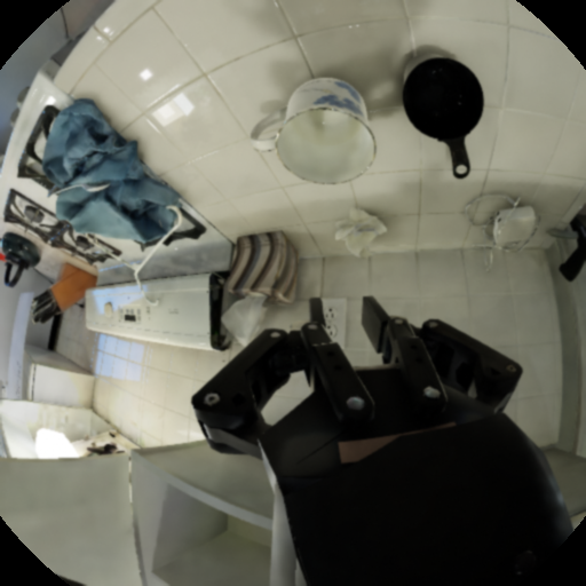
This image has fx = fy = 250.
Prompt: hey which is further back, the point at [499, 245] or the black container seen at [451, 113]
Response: point at [499, 245]

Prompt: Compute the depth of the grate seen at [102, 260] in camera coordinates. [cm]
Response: 74.9

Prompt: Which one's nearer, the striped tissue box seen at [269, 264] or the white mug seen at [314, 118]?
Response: white mug

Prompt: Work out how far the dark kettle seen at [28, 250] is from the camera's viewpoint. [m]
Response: 0.588

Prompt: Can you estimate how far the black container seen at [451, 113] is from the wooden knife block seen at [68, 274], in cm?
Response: 133.1

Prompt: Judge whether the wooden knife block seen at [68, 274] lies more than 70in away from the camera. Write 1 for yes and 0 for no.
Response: 0

